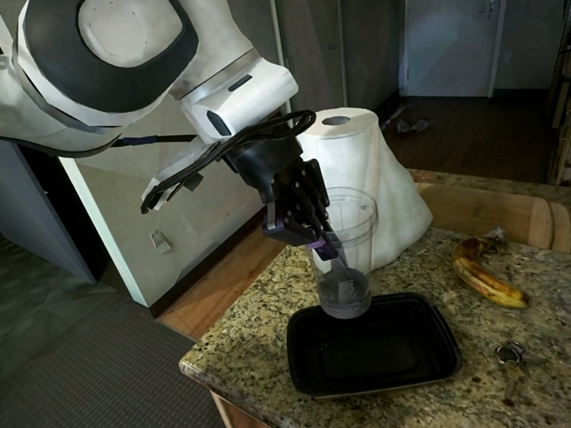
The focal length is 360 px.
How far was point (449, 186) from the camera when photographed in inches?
41.24

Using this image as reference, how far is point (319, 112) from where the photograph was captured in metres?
0.641

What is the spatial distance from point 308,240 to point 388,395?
26.9 cm

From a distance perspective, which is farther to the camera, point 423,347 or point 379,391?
point 423,347

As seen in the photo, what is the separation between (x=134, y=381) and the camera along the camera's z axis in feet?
5.604

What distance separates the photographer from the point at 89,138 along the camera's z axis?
0.956 ft

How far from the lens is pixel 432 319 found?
0.535 m

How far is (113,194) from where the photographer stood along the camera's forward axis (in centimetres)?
167.6

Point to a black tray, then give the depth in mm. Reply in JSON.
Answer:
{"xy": [380, 359], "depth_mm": 527}

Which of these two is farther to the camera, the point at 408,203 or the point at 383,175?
the point at 408,203

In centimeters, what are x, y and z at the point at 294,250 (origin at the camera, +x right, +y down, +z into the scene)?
(1.8, 7.8, 77.9)

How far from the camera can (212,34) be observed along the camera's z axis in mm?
291

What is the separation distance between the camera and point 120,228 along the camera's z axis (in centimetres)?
173.7

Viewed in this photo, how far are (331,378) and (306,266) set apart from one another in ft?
0.823

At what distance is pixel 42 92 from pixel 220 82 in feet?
0.408

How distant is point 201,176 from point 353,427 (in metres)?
0.361

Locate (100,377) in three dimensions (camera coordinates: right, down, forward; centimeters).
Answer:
(-89.1, 78.9, 175.6)

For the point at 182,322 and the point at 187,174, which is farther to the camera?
the point at 182,322
